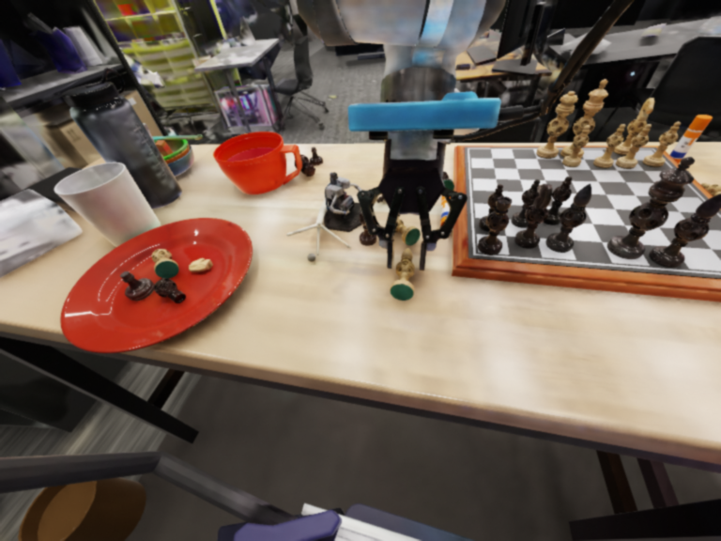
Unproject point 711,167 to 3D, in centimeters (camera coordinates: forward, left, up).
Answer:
(51.6, -62.4, 18.3)

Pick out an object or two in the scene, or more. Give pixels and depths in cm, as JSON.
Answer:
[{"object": "dark water bottle", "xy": [123, 126], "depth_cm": 49.9}, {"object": "white cup", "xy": [120, 201], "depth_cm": 46.6}]

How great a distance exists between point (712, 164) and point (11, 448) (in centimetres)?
242.1

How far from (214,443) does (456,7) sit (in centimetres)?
149.6

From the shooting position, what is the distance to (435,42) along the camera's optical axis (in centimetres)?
26.6

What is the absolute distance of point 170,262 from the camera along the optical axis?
431mm

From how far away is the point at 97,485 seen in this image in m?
0.91

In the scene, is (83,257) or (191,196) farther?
(191,196)

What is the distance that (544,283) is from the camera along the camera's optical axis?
371mm

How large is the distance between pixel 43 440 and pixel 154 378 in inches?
17.49

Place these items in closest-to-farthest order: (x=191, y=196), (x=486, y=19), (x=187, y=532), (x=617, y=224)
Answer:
(x=486, y=19) → (x=617, y=224) → (x=191, y=196) → (x=187, y=532)

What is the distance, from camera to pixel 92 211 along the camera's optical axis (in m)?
0.45

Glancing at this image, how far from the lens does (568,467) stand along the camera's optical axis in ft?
3.38

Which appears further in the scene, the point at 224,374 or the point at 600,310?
the point at 224,374

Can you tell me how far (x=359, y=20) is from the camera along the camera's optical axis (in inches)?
9.57

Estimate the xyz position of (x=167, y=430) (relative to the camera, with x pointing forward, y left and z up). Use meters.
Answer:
(1.070, 0.712, -0.591)

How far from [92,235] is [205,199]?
0.21 m

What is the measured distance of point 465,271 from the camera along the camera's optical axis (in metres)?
0.39
